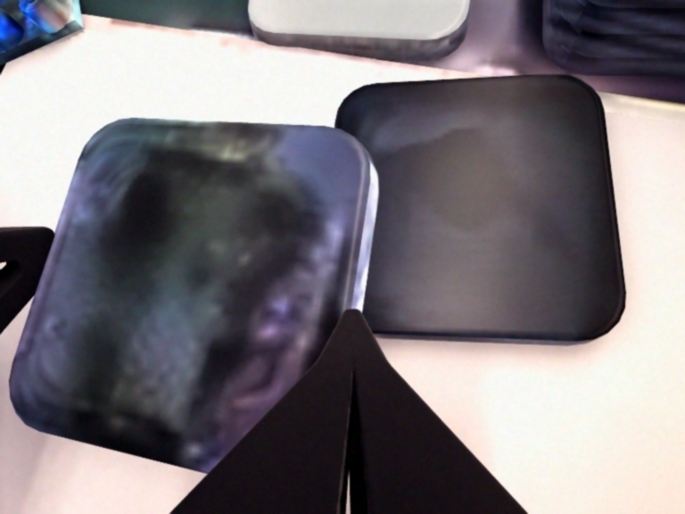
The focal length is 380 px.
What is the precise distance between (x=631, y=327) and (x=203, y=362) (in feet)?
0.54

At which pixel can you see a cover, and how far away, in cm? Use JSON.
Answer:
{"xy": [589, 22], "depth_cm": 15.8}

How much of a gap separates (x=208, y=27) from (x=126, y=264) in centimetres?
16.4

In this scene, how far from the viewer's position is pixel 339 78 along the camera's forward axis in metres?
0.20

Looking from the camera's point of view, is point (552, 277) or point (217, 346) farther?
point (552, 277)

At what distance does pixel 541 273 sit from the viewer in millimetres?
150

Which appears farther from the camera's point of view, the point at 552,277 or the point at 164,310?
the point at 552,277

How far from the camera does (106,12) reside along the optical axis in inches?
9.31

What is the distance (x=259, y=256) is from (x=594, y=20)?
164mm

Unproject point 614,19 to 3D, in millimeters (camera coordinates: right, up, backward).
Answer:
(109, 95, -153)

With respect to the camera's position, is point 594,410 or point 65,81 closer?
point 594,410

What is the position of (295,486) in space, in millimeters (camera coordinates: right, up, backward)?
(-6, -28, -47)

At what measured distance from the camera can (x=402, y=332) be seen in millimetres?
153

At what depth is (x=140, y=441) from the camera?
118 mm

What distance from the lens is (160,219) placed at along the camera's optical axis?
13.5 cm

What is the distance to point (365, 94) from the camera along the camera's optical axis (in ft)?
0.58

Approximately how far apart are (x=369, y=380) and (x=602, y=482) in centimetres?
13.2

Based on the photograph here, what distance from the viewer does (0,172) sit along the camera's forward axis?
0.21 metres
